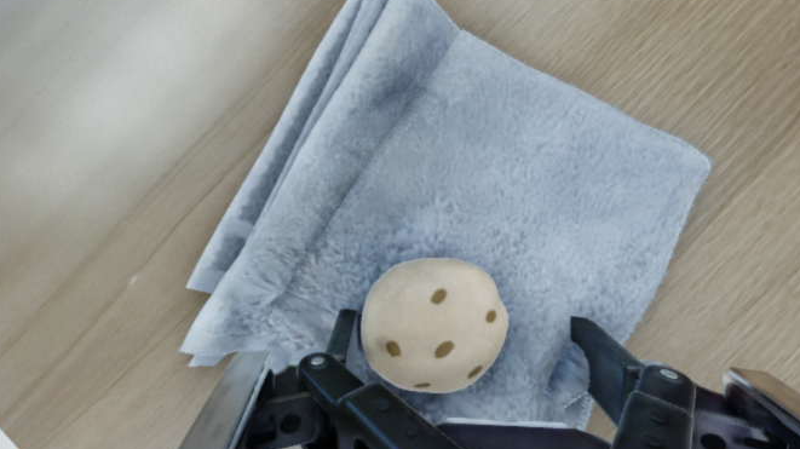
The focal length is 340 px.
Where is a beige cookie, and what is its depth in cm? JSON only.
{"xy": [415, 305], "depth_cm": 11.1}
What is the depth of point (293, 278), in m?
0.141
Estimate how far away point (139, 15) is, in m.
0.170
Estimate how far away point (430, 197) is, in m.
0.139
